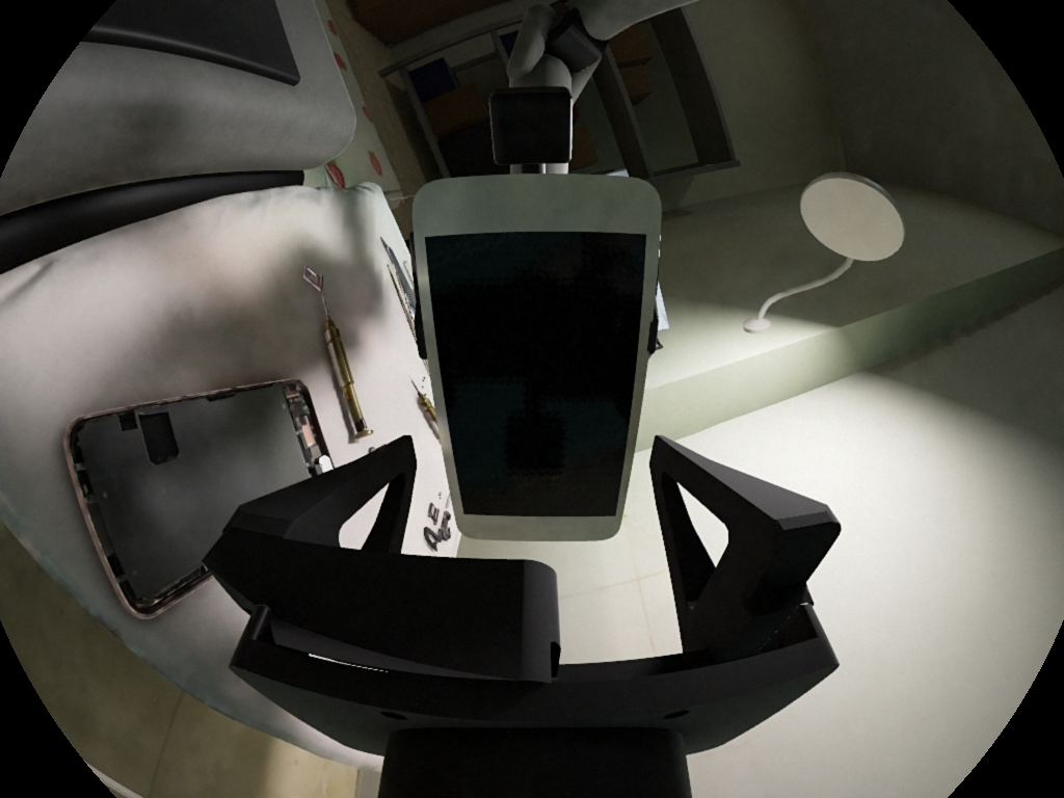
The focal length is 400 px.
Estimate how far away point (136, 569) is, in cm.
8.3
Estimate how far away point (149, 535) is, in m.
0.094
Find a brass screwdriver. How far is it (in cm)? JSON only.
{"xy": [345, 378], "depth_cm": 26.4}
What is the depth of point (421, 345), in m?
0.133
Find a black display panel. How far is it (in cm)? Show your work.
Pixel: (496, 339)
Edges: (427, 357), (648, 357)
Span in the image = 648 - 427 = 221 px
True span ≈ 7.8 cm
Distance from the camera = focal length × true span / span in the image = 400 × 7.8 / 221 = 14.1 cm
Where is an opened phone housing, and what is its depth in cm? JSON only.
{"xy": [290, 389], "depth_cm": 21.4}
